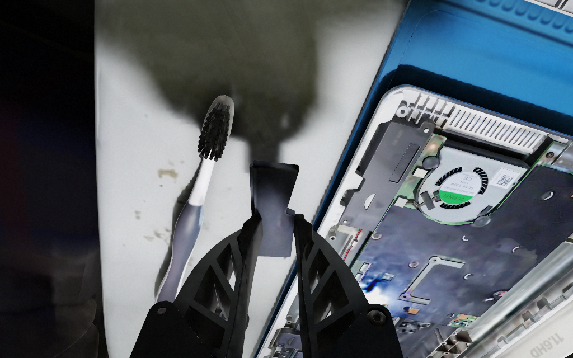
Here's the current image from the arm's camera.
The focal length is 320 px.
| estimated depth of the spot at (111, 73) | 15.3 centimeters |
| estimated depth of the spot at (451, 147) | 16.2 centimeters |
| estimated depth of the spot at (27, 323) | 63.5 centimeters |
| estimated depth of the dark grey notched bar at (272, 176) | 13.4 centimeters |
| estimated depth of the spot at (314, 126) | 17.0 centimeters |
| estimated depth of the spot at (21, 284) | 59.9 centimeters |
